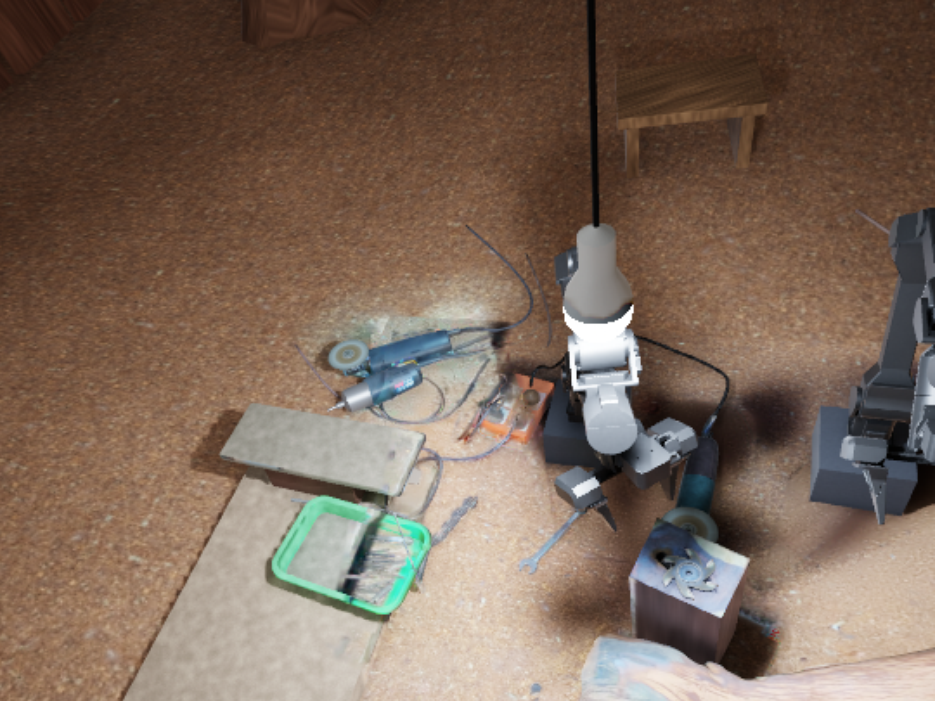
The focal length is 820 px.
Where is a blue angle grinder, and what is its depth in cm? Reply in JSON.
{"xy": [376, 360], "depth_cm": 182.7}
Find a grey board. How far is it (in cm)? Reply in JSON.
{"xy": [347, 442], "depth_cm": 159.2}
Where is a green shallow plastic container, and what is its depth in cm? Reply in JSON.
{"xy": [340, 532], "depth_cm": 156.1}
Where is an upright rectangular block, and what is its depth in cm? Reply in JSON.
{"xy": [715, 620], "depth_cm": 111.1}
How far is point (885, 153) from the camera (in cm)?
198.0
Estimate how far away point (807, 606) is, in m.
1.312
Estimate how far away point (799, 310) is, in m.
1.713
